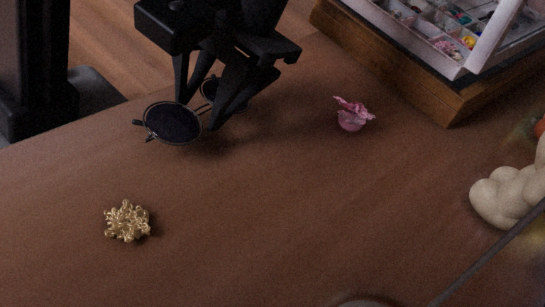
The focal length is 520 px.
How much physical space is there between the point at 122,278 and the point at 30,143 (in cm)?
14.6

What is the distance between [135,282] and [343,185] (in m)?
0.223

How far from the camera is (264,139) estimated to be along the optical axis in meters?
0.518

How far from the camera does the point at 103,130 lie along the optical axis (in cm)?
46.2

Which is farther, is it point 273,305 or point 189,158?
point 189,158

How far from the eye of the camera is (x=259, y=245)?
0.423m

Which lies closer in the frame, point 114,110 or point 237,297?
point 237,297

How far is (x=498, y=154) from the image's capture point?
627mm

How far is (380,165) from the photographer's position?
54.3 centimetres

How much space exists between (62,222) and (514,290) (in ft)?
1.288

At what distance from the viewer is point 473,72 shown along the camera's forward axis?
23.67 inches

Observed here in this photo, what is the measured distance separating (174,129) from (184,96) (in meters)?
0.047

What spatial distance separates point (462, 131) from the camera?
2.096 feet

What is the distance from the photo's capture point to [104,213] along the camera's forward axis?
1.281 ft

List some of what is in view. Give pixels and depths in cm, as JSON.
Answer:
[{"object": "black round sunglasses", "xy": [164, 119], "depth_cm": 44.9}, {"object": "pink flower ornament", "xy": [353, 121], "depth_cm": 54.9}, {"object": "gold chain jewelry", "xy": [126, 219], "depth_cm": 39.3}, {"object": "thin-stemmed decorative stand", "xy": [496, 246], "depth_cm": 29.0}]

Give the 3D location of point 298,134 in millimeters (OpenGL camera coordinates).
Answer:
(27, 20, -540)

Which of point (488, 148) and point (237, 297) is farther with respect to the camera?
point (488, 148)

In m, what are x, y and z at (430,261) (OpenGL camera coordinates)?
(0.142, -0.097, -0.468)
